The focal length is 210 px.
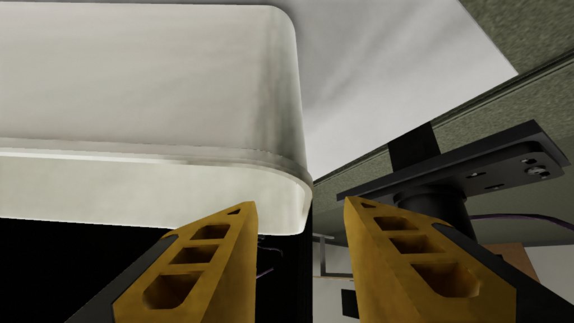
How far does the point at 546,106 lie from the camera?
0.935m

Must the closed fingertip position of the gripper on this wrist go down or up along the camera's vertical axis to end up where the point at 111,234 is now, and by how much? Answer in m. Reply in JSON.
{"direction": "down", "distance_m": 0.416}

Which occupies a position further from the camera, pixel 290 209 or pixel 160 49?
pixel 290 209

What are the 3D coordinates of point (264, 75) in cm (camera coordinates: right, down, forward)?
(-0.8, -2.9, 6.9)

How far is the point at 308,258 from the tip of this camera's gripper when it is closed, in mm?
1651

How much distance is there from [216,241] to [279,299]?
1733 millimetres

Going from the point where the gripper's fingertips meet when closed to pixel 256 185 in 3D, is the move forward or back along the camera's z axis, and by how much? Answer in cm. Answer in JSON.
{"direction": "forward", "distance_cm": 4.8}

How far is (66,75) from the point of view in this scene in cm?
7.0

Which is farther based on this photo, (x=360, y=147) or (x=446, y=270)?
(x=360, y=147)

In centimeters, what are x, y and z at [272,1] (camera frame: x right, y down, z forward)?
(-0.7, -7.8, 10.0)

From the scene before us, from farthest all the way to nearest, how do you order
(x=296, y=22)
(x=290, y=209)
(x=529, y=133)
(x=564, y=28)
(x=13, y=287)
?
(x=13, y=287)
(x=564, y=28)
(x=529, y=133)
(x=290, y=209)
(x=296, y=22)

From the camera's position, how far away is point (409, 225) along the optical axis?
0.066 m

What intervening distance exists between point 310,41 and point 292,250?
1.774 m

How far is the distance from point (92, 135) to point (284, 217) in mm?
100

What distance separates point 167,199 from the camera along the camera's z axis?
14.0 centimetres

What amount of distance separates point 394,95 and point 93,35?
166mm

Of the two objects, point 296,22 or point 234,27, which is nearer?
point 234,27

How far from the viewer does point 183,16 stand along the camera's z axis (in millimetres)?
92

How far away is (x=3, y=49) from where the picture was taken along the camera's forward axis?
8.0 centimetres

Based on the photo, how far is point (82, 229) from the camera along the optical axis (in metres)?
1.186

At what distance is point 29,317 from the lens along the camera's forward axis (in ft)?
3.062

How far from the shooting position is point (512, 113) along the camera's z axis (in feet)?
3.223

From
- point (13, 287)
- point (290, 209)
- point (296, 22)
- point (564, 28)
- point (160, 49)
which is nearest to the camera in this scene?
point (160, 49)

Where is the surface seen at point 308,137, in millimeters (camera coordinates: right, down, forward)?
(20, -23, 192)

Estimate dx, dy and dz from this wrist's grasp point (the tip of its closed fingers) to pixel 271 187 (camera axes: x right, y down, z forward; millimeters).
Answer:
(-17, -3, 47)

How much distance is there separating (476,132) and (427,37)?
1385mm

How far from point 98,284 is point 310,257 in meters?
1.299
